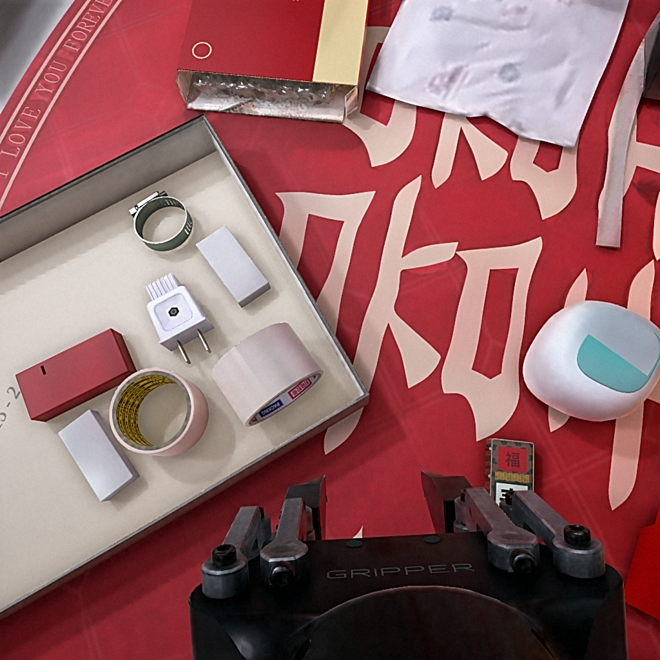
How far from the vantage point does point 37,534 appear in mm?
295

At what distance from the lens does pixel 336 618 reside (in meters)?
0.083

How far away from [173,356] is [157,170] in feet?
0.422

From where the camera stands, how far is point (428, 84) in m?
0.361

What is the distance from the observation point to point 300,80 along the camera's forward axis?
345 millimetres

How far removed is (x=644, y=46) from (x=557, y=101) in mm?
74

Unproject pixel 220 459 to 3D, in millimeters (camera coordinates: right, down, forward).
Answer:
(-65, 78, 302)

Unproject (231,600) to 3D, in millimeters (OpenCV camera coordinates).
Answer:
(-21, 57, 107)

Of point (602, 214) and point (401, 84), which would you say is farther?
point (401, 84)

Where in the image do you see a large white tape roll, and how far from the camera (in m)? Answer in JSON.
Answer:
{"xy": [264, 381], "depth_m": 0.260}

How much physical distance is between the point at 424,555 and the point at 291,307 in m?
0.220

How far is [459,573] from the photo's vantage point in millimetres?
112

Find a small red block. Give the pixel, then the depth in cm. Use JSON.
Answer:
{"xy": [102, 370], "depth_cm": 30.4}

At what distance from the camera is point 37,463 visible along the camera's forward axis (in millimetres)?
306

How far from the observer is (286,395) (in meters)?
0.306

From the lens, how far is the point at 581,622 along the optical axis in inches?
3.74

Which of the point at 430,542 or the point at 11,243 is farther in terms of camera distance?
the point at 11,243

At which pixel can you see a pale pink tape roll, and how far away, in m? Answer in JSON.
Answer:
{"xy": [120, 404], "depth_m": 0.287}

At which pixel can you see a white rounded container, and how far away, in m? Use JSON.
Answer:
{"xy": [620, 361], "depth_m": 0.260}

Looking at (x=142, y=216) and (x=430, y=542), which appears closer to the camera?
(x=430, y=542)

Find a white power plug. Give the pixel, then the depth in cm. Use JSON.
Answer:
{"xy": [164, 308], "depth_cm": 30.9}

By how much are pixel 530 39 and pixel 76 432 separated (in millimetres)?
408

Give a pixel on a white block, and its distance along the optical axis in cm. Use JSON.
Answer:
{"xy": [107, 456], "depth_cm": 29.4}
